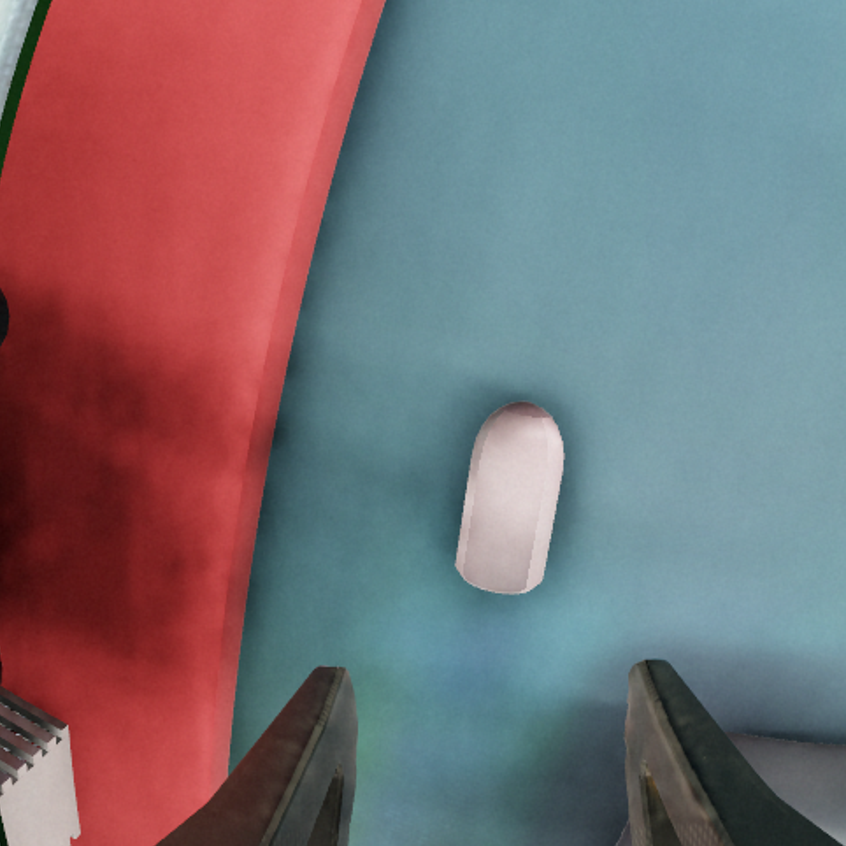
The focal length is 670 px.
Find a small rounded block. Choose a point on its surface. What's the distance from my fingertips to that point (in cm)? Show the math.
Where the fingertips would meet: at (490, 690), depth ≈ 9.3 cm
Small rounded block: at (516, 466), depth ≈ 11.4 cm
Forward = object depth - fingertip depth = 11.4 - 9.3 = 2.1 cm
Right of the fingertips ≈ 0.4 cm
Down from the fingertips ≈ -3.2 cm
Distance = √(forward² + right² + down²) = √(2.1² + 0.4² + (-3.2)²) = 3.8 cm
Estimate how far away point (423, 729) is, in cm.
13.3
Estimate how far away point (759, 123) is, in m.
0.121
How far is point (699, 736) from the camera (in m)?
0.070
